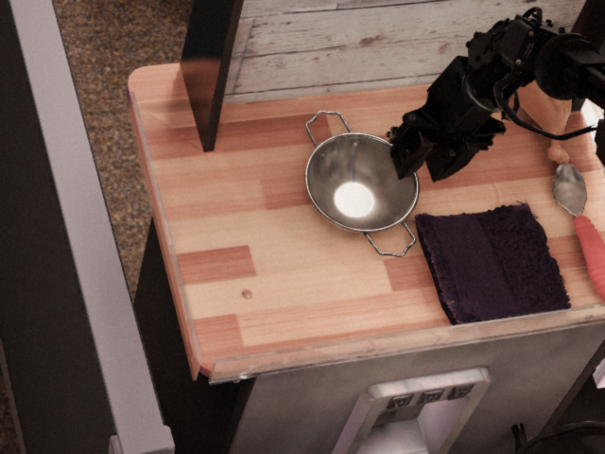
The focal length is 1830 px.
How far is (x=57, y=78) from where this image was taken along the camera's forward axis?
133.4cm

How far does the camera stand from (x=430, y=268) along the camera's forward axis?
148.7 cm

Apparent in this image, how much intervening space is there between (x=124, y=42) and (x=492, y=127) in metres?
0.84

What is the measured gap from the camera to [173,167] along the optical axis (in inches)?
58.90

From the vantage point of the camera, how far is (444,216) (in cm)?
151.4

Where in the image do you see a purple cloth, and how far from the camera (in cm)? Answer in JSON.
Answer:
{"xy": [511, 260], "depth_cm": 149.7}

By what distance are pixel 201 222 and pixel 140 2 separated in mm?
831

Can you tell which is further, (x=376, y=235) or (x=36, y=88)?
(x=376, y=235)

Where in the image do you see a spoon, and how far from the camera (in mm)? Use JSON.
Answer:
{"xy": [571, 189], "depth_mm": 1557}

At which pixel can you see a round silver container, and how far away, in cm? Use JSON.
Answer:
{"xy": [344, 165], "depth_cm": 152.1}

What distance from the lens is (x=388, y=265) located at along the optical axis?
4.875ft

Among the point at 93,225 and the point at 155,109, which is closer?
the point at 93,225

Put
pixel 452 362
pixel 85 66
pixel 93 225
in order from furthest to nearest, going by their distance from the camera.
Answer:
pixel 85 66
pixel 452 362
pixel 93 225

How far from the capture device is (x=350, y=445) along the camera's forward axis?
1.62 m

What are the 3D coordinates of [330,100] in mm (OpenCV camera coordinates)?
(24, -108, 1562)

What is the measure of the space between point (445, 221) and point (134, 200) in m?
0.67

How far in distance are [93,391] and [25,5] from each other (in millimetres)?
303

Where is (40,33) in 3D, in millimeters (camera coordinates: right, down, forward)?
(-194, -143, 1353)

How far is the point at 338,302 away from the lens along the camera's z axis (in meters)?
1.46

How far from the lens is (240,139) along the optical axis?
4.998 feet
